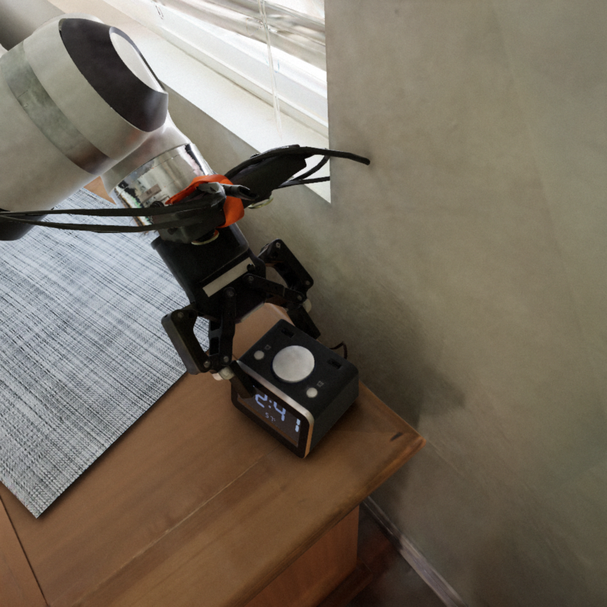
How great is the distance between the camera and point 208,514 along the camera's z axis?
0.47m

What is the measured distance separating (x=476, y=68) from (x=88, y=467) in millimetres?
469

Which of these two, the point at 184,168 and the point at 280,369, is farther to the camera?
the point at 280,369

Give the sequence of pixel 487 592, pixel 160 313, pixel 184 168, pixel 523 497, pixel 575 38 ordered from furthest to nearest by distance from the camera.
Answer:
pixel 487 592 > pixel 160 313 > pixel 523 497 > pixel 184 168 > pixel 575 38

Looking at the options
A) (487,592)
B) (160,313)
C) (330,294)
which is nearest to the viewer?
(160,313)

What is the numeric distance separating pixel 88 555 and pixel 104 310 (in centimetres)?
27.7

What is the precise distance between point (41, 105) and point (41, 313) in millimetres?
367

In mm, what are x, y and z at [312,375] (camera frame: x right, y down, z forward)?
(8, 66, 482)

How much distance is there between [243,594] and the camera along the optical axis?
43.2 centimetres

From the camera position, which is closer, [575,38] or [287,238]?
[575,38]

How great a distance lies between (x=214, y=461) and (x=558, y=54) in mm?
422

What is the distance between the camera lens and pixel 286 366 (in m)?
0.49

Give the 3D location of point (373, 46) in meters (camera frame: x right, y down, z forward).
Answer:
(0.051, -0.190, 0.391)

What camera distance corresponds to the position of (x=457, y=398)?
564mm

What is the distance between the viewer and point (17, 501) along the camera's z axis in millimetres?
493

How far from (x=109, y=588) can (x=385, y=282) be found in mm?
376

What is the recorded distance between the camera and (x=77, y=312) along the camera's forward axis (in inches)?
24.93

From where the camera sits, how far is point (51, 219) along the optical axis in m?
0.75

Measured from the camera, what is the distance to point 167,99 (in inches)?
15.99

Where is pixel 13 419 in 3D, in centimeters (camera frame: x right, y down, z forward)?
(-29.8, 11.9, 54.5)

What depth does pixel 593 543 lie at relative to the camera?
0.51 m

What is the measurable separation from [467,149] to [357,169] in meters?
0.14

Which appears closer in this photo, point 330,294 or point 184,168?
point 184,168
